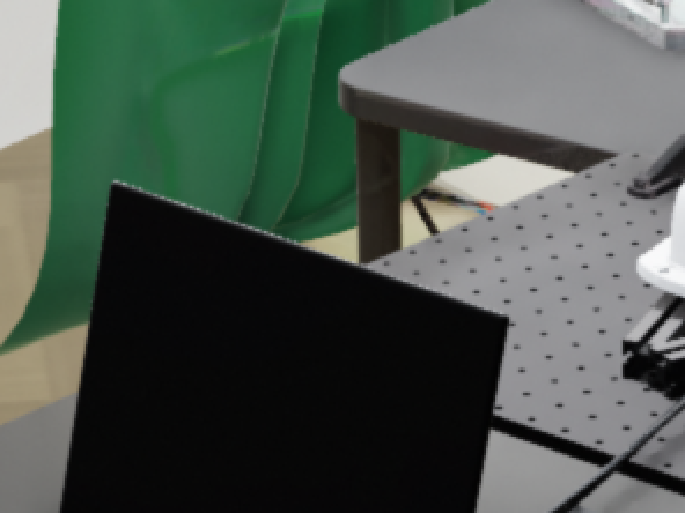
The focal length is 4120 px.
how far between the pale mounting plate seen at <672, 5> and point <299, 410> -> 1.16 m
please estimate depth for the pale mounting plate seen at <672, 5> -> 3.65 m
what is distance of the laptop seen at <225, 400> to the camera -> 2.62 m
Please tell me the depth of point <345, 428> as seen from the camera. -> 2.55 m
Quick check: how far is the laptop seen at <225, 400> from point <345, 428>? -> 0.10 m
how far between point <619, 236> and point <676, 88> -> 0.39 m
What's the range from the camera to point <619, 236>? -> 3.16 m
